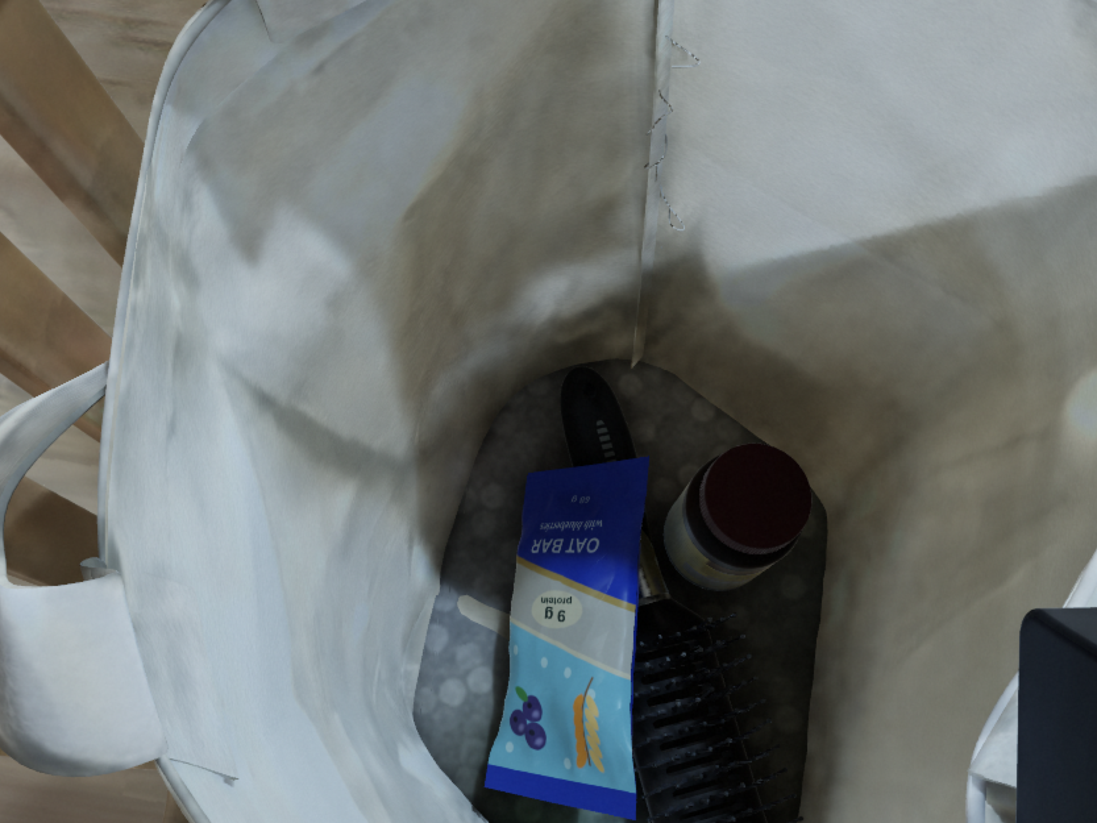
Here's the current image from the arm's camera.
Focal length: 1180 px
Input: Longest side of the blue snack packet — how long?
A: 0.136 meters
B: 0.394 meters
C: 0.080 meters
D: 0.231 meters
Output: A
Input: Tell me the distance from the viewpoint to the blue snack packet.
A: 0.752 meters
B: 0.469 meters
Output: B
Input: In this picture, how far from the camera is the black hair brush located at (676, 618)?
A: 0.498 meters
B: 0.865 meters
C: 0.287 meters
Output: A
